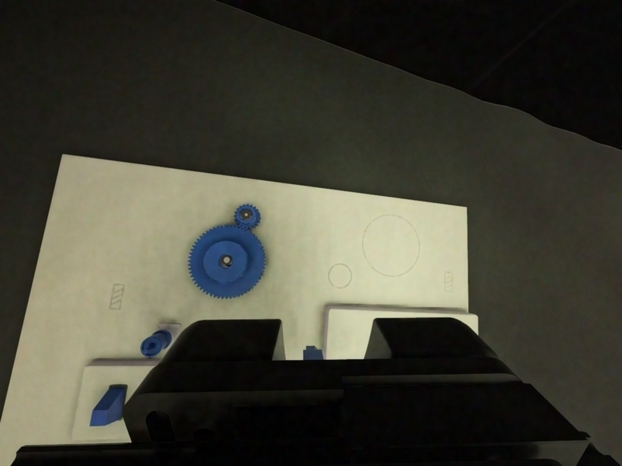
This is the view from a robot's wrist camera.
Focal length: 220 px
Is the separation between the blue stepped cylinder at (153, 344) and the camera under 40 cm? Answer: yes
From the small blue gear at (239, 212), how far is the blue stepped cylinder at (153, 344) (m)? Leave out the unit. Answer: 0.112
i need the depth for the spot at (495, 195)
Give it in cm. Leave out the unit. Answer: 26.2
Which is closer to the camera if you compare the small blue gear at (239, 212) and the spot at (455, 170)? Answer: small blue gear at (239, 212)
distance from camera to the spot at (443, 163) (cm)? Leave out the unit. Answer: 25.5
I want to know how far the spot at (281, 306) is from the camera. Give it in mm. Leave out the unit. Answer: 200
